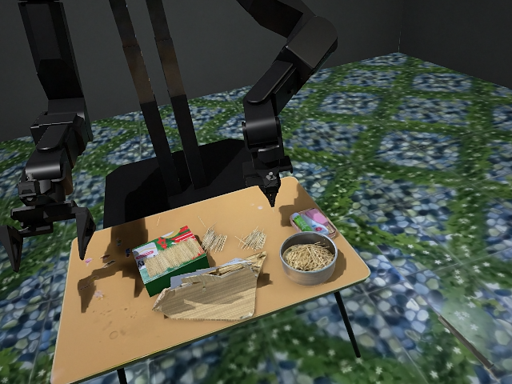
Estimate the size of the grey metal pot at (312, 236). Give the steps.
Actual size ≈ 11.1 cm
Edge pixels: (280, 258), (336, 258)
Apparent size = 336 - 280 = 56 px
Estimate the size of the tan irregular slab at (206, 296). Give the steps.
Actual size ≈ 21.1 cm
Edge pixels: (152, 310), (256, 284)
Apparent size = sqrt((256 - 152)^2 + (310 - 284)^2) = 107 px
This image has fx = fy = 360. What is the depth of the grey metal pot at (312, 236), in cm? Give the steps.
Distance = focal length * actual size / apparent size = 360 * 11.1 / 56 = 71.4 cm
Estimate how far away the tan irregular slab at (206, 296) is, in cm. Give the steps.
Distance = focal length * actual size / apparent size = 360 * 21.1 / 107 = 71.0 cm
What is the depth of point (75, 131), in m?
0.85
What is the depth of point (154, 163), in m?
1.51
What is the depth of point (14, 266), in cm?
59.6
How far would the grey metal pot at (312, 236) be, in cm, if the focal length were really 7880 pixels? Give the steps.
Distance = focal length * actual size / apparent size = 7880 * 11.1 / 56 = 1561.9 cm
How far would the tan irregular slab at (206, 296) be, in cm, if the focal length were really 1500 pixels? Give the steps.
Distance = focal length * actual size / apparent size = 1500 * 21.1 / 107 = 295.8 cm
